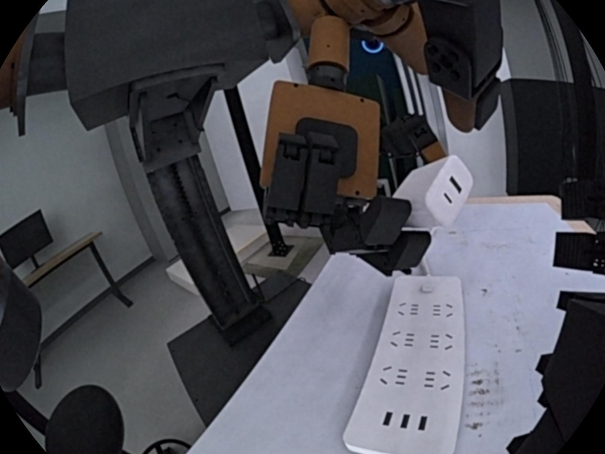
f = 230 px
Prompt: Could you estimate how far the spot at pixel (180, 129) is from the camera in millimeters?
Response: about 452 millimetres

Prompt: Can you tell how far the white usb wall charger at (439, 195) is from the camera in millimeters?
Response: about 122 millimetres

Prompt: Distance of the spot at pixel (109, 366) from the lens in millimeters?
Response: about 1000 millimetres

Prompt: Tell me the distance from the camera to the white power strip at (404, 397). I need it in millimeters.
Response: about 140 millimetres

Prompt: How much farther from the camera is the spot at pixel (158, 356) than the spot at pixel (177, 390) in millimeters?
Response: about 236 millimetres

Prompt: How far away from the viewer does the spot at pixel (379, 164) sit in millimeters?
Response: about 1913 millimetres

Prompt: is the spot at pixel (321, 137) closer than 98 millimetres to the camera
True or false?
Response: false

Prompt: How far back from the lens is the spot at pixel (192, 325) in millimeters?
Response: about 1324 millimetres

